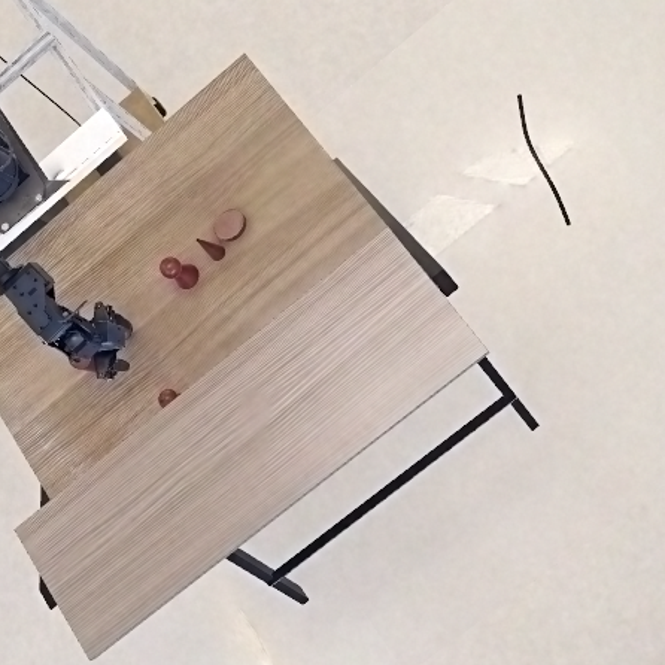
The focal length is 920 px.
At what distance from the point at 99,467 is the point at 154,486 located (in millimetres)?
83

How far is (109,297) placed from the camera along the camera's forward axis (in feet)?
4.47

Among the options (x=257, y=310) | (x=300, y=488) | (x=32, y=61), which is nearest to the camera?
(x=300, y=488)

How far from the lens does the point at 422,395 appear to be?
3.580 feet

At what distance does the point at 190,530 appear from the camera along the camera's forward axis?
3.737 feet

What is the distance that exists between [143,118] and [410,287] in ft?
3.71

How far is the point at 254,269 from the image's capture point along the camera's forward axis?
1311 millimetres

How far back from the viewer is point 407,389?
109.7 centimetres

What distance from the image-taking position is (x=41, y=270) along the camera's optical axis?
1.09m

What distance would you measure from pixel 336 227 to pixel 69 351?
0.41 m

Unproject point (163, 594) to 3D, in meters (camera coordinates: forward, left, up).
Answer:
(1.135, 0.211, -0.326)

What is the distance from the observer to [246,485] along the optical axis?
1129mm

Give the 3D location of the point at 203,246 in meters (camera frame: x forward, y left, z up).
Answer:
(1.278, 0.180, 0.120)

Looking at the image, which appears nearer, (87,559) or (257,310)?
(87,559)

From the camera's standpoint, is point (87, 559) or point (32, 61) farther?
point (32, 61)

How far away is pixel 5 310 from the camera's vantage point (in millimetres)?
1407

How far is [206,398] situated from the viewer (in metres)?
1.16

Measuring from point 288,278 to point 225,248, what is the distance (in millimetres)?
108

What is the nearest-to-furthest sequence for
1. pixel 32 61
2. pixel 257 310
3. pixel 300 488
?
pixel 300 488 < pixel 257 310 < pixel 32 61

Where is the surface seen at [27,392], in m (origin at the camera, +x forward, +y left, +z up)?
(1.374, 0.459, -0.091)

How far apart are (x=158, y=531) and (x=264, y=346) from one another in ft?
0.88

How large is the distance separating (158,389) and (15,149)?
1.541ft

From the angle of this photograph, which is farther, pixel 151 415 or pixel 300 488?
pixel 151 415
